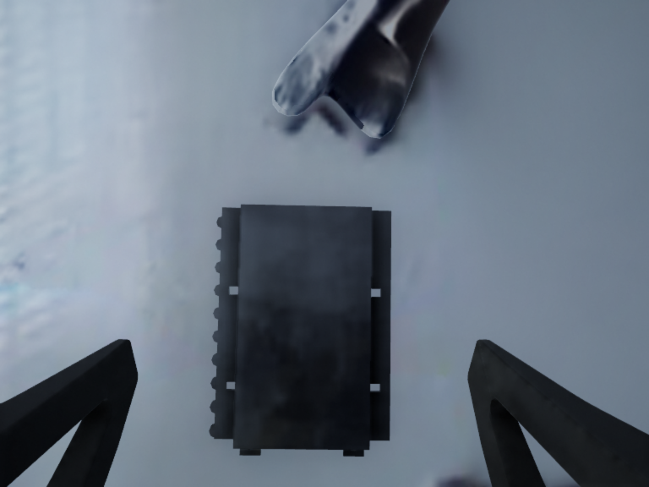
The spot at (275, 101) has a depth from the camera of 0.167m.
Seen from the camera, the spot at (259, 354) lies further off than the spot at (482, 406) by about 0.053m.
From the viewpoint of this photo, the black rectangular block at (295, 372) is 0.159m away.
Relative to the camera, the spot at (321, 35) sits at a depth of 0.161m.
